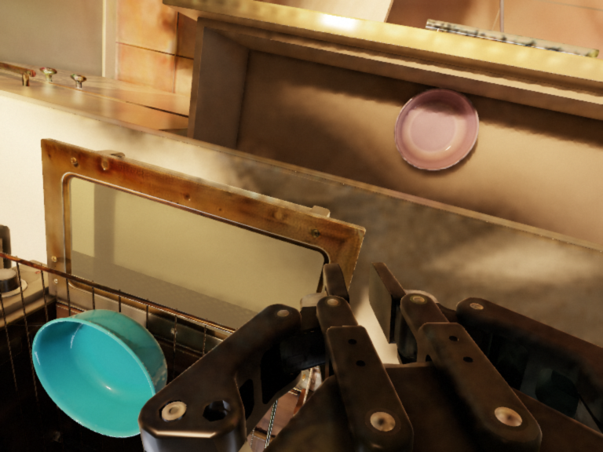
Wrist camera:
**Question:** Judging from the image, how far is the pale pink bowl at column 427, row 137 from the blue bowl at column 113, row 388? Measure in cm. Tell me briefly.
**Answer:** Roughly 51.8 cm in a straight line.

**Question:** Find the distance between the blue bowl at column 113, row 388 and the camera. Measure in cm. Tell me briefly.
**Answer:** Roughly 31.8 cm from the viewpoint.

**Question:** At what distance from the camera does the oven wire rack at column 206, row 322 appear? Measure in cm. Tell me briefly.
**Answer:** Depth: 26.9 cm.

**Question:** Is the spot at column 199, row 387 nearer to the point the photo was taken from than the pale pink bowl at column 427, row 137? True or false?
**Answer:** True.

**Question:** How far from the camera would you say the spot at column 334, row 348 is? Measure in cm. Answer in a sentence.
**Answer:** I'd say 9.1 cm.

